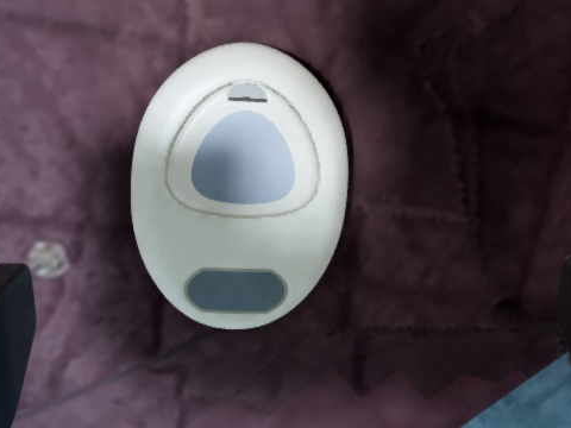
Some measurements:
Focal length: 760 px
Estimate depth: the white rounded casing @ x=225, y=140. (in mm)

Roughly 179 mm.

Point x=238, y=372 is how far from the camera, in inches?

Roughly 8.6 in.

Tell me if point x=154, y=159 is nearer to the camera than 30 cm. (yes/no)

Yes.

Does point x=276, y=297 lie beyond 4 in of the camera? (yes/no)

Yes.

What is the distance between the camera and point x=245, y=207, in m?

Roughly 0.184 m.

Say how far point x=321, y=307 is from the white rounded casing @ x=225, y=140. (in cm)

Roughly 6.2 cm.

